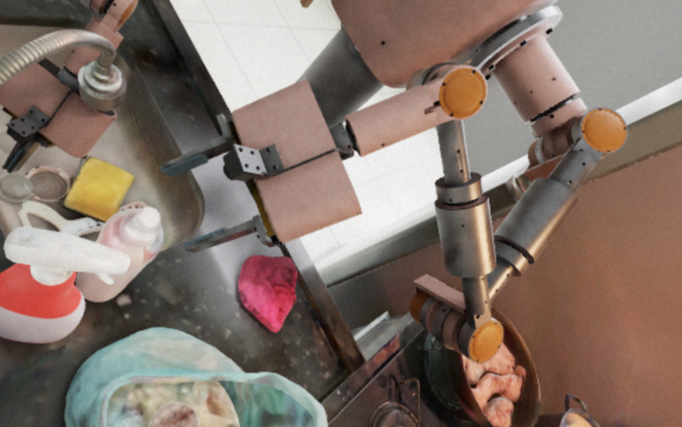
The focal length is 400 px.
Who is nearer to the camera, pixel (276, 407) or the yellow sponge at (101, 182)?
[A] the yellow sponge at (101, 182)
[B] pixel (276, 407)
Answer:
[B] pixel (276, 407)
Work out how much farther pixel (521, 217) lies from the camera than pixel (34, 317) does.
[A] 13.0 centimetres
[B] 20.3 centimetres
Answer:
[B] 20.3 centimetres
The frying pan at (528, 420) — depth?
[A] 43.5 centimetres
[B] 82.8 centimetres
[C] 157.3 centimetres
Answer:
[B] 82.8 centimetres
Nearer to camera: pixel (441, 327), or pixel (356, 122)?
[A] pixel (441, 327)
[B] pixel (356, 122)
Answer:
[B] pixel (356, 122)
